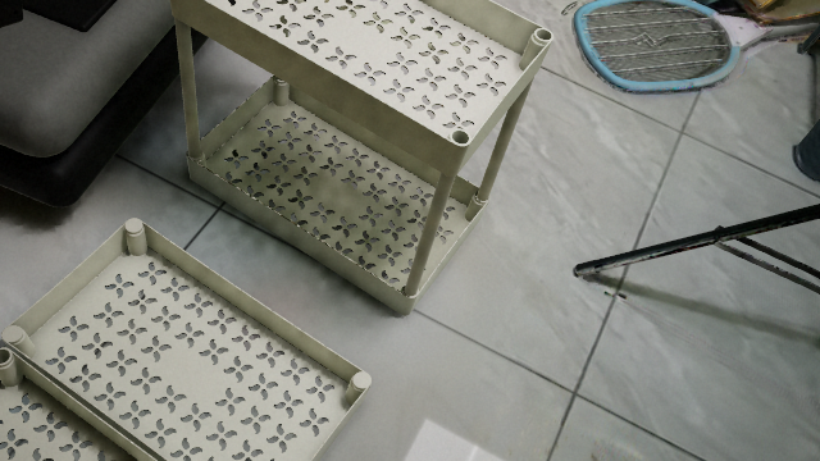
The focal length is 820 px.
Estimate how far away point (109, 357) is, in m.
0.902
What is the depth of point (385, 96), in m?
0.813
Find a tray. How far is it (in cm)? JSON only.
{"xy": [200, 372], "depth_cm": 90.9}
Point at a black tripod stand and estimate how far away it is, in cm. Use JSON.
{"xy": [728, 232], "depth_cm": 94.4}
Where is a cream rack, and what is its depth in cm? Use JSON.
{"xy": [396, 136], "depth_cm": 77.1}
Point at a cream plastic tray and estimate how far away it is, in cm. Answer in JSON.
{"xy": [42, 388], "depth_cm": 86.9}
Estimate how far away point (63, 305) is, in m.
0.925
